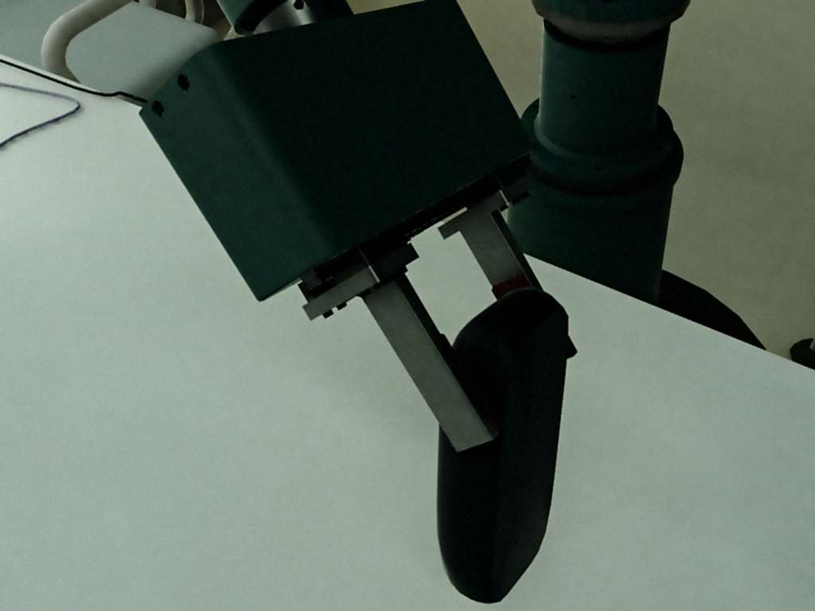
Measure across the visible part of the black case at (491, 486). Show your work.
True span: about 12.8 cm
Endpoints: (479, 603), (513, 290)
Span in the image = sqrt((513 - 479)^2 + (603 - 290)^2) = 315 px
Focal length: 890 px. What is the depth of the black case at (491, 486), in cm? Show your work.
Distance = focal length * true span / span in the image = 890 * 12.8 / 315 = 36.2 cm
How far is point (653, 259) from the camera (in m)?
0.837
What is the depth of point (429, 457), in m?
0.508
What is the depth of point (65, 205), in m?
0.687
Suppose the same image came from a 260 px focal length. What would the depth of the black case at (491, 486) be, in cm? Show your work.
Distance = focal length * true span / span in the image = 260 * 12.8 / 315 = 10.6 cm
